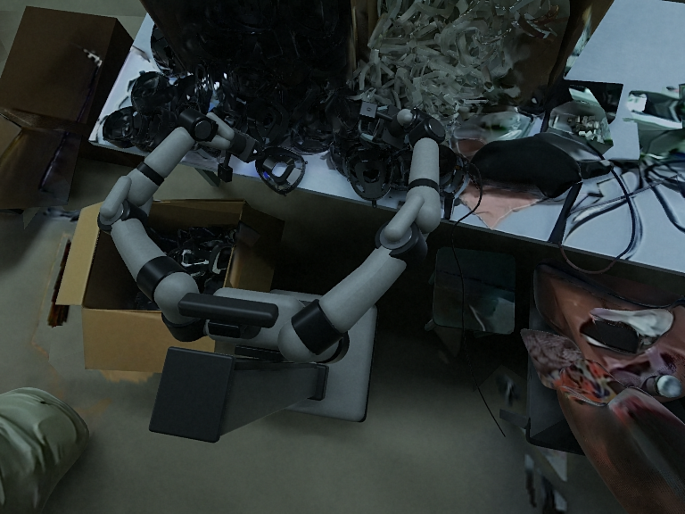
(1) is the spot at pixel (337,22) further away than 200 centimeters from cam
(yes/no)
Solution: no
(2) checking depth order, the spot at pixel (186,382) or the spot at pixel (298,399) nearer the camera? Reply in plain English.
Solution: The spot at pixel (186,382) sits closer.
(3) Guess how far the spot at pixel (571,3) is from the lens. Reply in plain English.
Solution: The depth is 116.8 centimeters.
